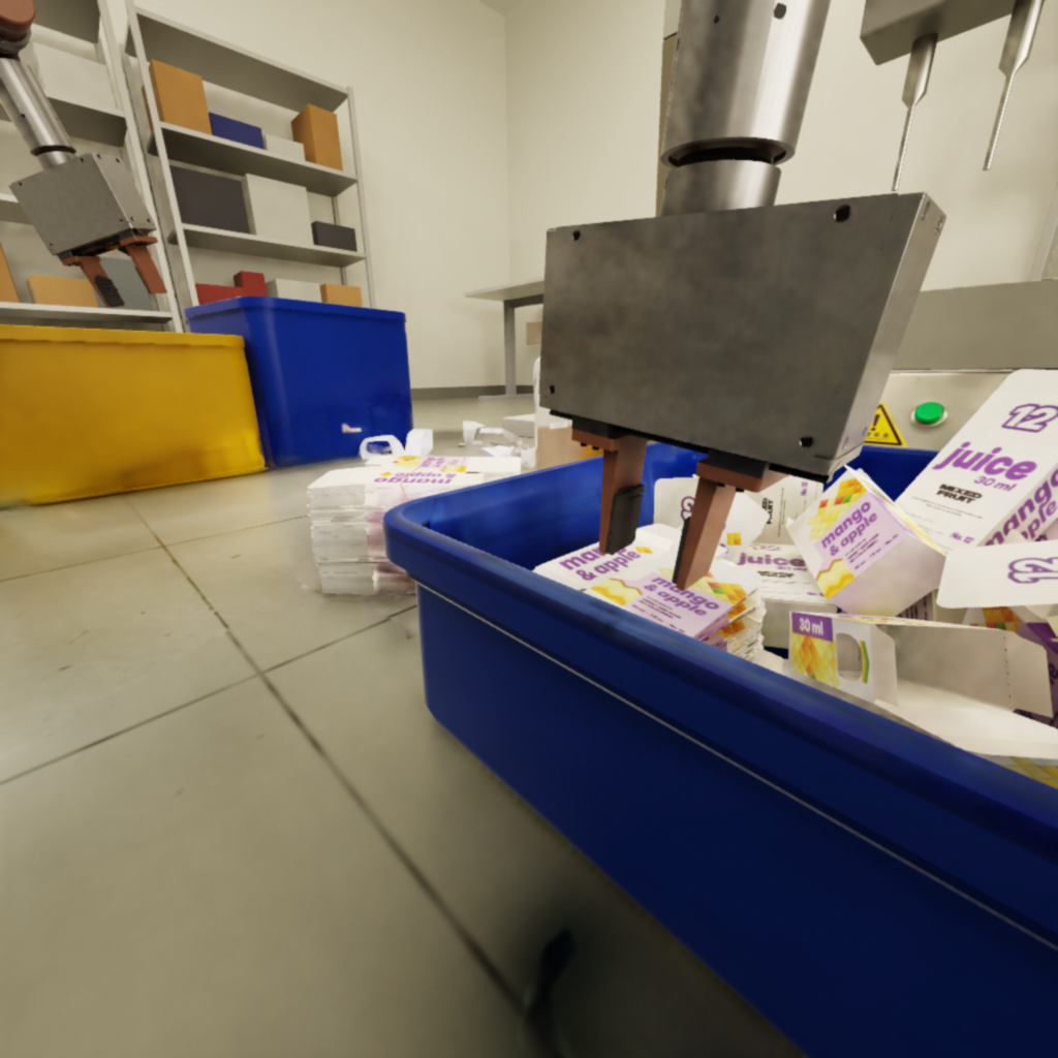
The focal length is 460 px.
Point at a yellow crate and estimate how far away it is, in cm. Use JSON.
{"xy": [67, 392], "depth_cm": 83.4}
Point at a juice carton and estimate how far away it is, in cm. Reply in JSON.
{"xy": [1022, 565], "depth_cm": 24.0}
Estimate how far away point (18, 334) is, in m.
0.772
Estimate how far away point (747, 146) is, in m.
0.170
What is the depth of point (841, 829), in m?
0.126
